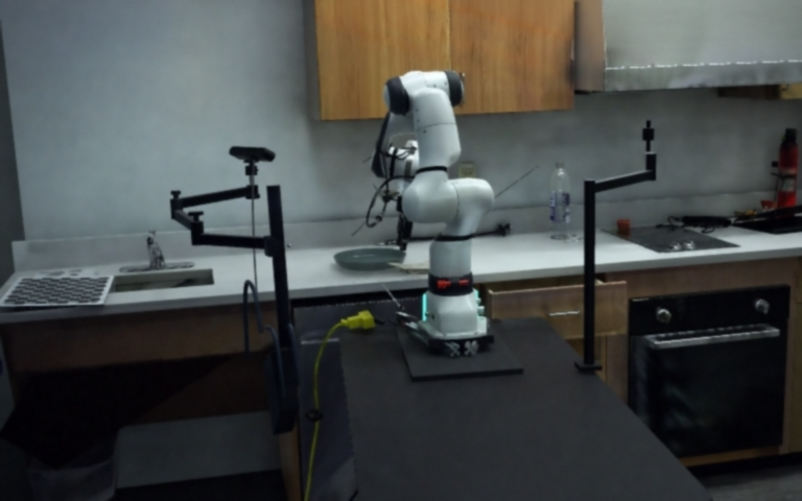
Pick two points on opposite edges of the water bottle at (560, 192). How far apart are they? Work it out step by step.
Real size ≈ 26.9 cm
Edge pixels: (560, 168), (560, 239)
Size in the image = 239 − 168 = 71 px
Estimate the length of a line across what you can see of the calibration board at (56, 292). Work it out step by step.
Real size ≈ 30.3 cm
Edge pixels: (5, 293), (108, 292)
Size in the image = √((108 − 5)² + (293 − 292)²) = 103 px
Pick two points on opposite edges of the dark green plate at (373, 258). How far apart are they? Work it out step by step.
Real size ≈ 23.7 cm
Edge pixels: (334, 259), (404, 259)
Size in the image = 404 − 334 = 70 px
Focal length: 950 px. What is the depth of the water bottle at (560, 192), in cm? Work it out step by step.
Depth = focal length × real size ÷ size in the image = 950 × 26.9 ÷ 71 = 359.9 cm
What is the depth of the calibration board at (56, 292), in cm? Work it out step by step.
Depth = focal length × real size ÷ size in the image = 950 × 30.3 ÷ 103 = 279.5 cm
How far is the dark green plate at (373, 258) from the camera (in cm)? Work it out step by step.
Depth = focal length × real size ÷ size in the image = 950 × 23.7 ÷ 70 = 321.6 cm
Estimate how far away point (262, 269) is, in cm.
323.1
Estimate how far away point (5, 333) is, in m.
2.80
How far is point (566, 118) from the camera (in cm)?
370.0
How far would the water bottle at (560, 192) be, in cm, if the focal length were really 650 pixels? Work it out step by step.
Depth = focal length × real size ÷ size in the image = 650 × 26.9 ÷ 71 = 246.3 cm
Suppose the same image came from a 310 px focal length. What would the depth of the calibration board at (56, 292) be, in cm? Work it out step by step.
Depth = focal length × real size ÷ size in the image = 310 × 30.3 ÷ 103 = 91.2 cm
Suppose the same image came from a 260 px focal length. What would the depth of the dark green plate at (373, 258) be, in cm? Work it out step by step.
Depth = focal length × real size ÷ size in the image = 260 × 23.7 ÷ 70 = 88.0 cm
